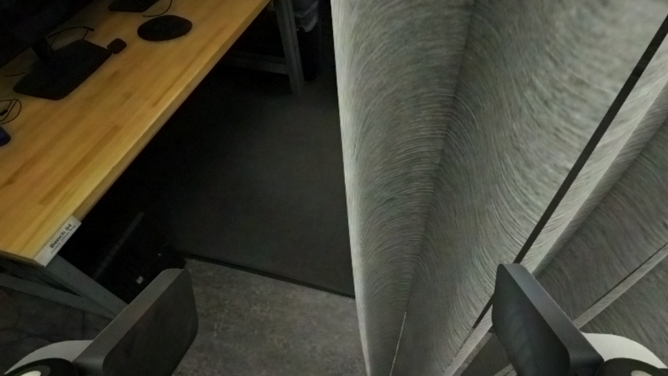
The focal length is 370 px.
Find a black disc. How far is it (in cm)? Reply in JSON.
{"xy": [183, 30], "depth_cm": 172.7}
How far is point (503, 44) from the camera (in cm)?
19.6
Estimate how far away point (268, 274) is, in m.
1.812
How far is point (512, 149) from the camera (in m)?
0.182
